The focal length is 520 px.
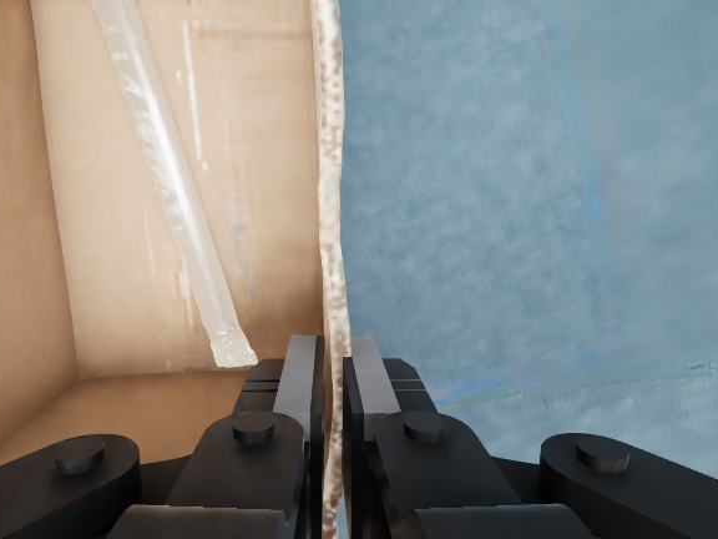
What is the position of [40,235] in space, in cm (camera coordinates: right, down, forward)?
(-13.9, -1.5, 21.7)

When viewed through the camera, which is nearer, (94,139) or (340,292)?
(340,292)

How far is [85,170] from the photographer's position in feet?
0.75

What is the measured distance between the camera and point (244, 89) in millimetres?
225

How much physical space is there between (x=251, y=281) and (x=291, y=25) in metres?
0.11

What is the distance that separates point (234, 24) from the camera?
8.67 inches

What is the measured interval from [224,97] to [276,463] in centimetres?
20.2

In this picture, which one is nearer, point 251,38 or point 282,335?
point 251,38

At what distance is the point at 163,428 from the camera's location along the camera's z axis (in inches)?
8.02

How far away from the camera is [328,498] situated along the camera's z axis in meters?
0.10

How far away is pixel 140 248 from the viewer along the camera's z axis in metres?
0.24

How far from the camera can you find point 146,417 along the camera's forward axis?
21.2 centimetres

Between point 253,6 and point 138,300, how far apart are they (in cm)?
14.1

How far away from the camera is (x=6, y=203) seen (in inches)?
7.63

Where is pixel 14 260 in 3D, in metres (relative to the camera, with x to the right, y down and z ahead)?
(-0.138, -0.004, 0.198)

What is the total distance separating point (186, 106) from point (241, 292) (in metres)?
0.09
